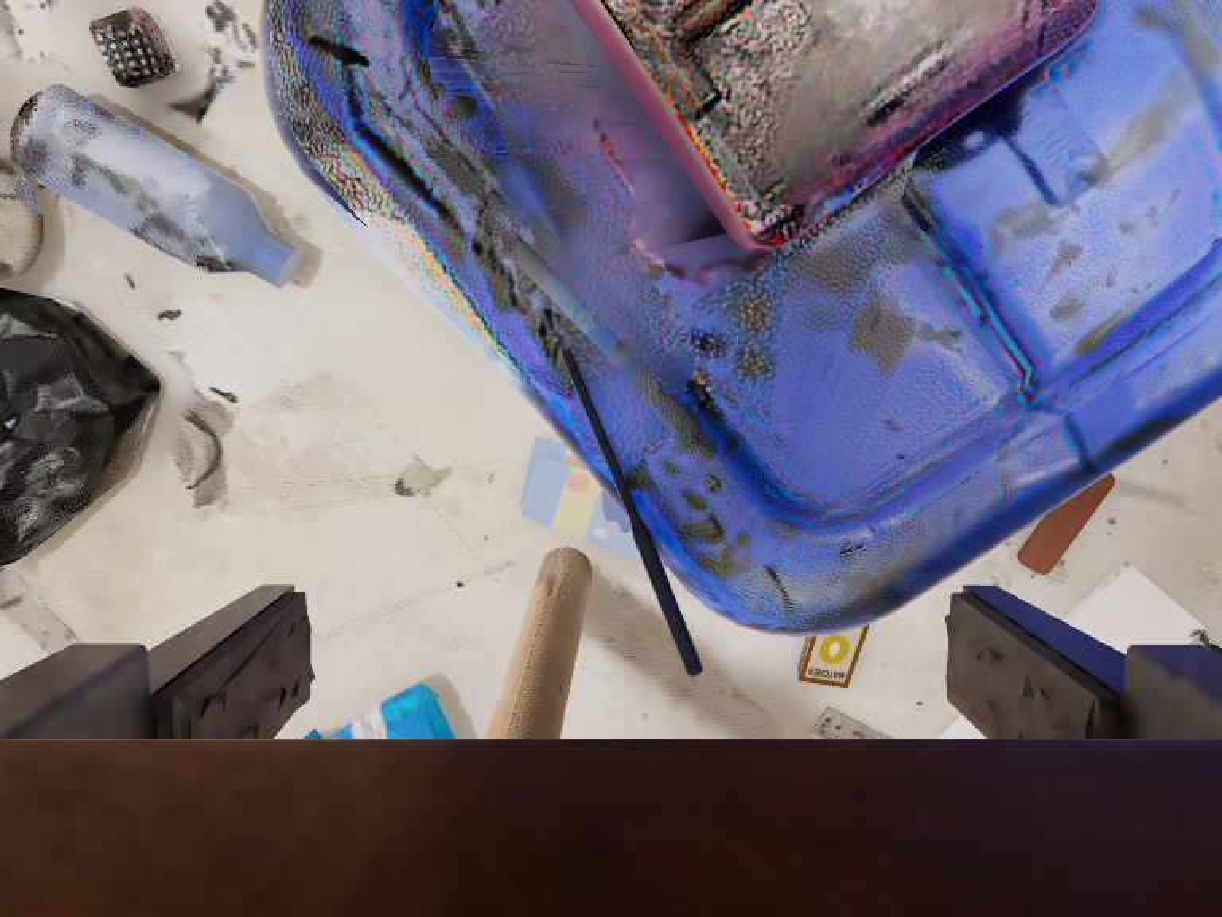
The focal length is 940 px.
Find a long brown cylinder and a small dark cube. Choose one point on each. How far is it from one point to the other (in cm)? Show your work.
Long brown cylinder: pixel (560, 594), depth ≈ 58.0 cm
Small dark cube: pixel (139, 31), depth ≈ 55.3 cm
Gap across the image ≈ 41.8 cm
Depth gap = 58.0 - 55.3 = 2.7 cm
Total distance = √(gap across the image² + depth gap²) = √(41.8² + 2.7²) = 41.9 cm
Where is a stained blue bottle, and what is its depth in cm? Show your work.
Location: (194, 210)
Opposite edges: (132, 235), (179, 150)
Size in the image = √((179 - 132)² + (235 - 150)²) = 97 px
Actual size ≈ 5.8 cm
Distance = focal length · actual size / size in the image = 940 · 5.8 / 97 = 56.2 cm
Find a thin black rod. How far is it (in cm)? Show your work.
Location: (677, 626)
Opposite edges: (568, 348), (696, 674)
Size in the image = √((696 - 568)² + (674 - 348)²) = 350 px
Actual size ≈ 10.1 cm
Distance = focal length · actual size / size in the image = 940 · 10.1 / 350 = 27.1 cm
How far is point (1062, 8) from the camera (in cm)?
18.5
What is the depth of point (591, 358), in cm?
25.1
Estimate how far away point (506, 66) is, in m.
0.236
